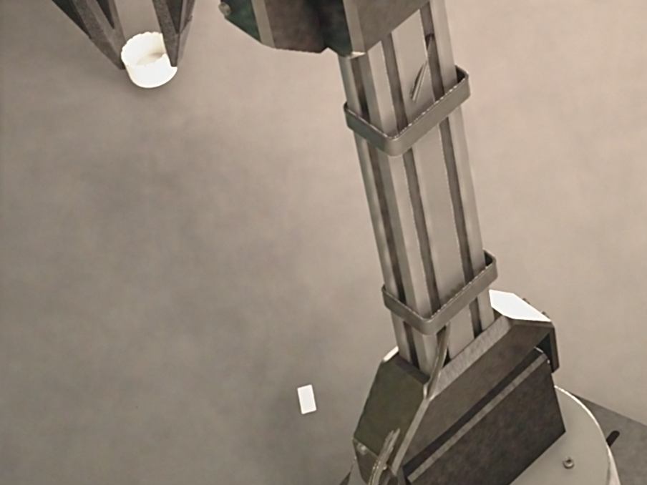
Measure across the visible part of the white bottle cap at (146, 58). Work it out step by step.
Physical size: about 3.5 cm
Opposite edges: (136, 35), (158, 85)
Size in pixels = sqrt((158 - 136)^2 + (85 - 35)^2) = 55 px
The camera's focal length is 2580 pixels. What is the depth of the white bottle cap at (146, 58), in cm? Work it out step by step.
Depth = focal length * physical size / size in pixels = 2580 * 3.5 / 55 = 164.2 cm
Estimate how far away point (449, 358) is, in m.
1.106
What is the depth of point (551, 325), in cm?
114.5
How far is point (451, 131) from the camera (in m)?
1.005
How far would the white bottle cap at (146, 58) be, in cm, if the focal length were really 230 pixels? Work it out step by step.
Depth = focal length * physical size / size in pixels = 230 * 3.5 / 55 = 14.6 cm
